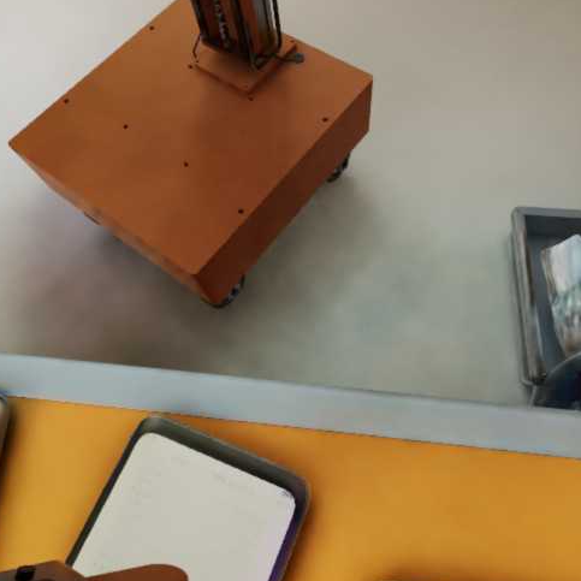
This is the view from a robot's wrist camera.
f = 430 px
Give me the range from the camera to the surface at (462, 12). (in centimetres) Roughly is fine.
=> 153 cm
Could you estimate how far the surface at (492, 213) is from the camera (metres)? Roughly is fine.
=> 1.19 m
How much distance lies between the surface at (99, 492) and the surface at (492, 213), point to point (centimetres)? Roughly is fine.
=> 123 cm
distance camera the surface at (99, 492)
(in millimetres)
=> 182 mm
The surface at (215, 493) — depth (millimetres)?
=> 167 mm
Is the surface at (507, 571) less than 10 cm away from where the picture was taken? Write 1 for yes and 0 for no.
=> 0
